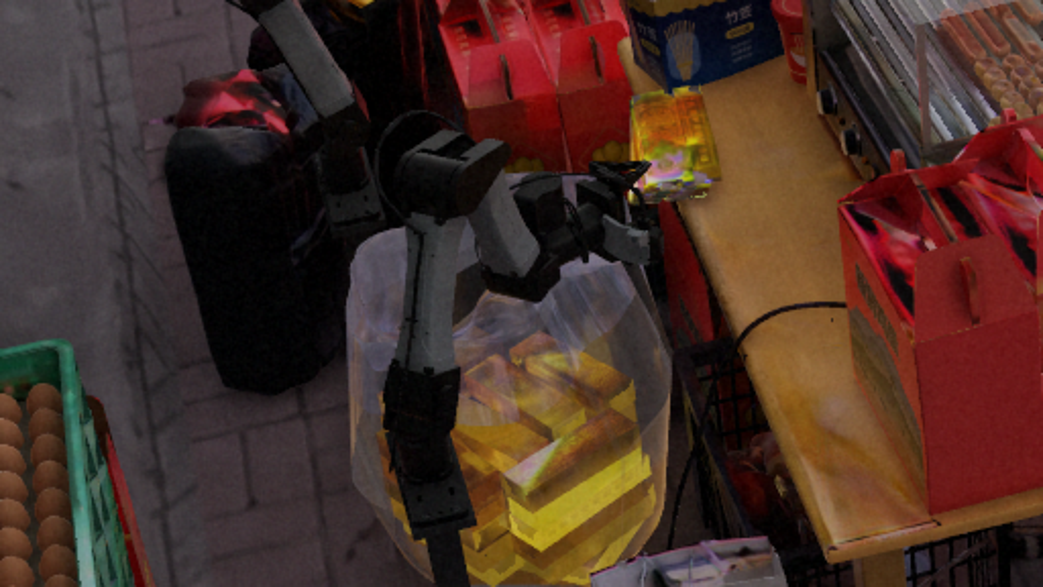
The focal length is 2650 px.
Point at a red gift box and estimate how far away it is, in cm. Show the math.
Position in the image: (919, 304)
Edges: (928, 167), (962, 507)
Apparent size = sqrt((962 - 928)**2 + (507 - 167)**2) = 342 px
Real size ~ 38.0 cm
Depth = focal length * real size / apparent size = 2650 * 38.0 / 342 = 294.4 cm
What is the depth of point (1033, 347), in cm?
283.2
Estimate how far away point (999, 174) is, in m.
3.02
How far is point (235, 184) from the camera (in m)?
3.98
